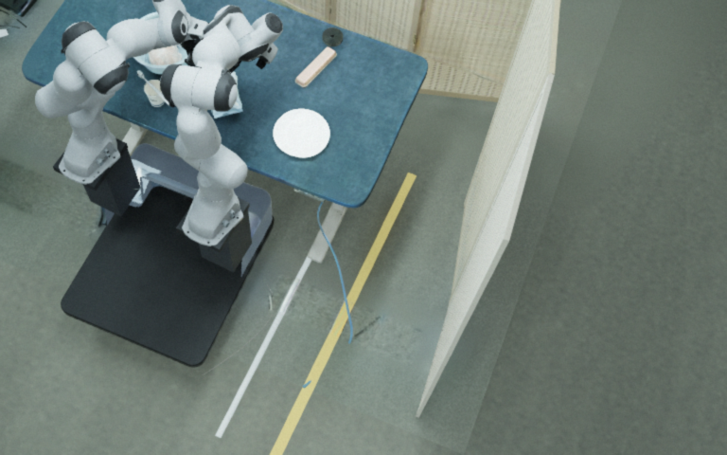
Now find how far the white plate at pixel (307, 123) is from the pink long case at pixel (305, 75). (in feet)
About 0.7 ft.
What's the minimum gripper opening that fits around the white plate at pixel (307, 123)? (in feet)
About 0.7 ft.
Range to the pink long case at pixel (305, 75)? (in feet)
About 10.8 ft.
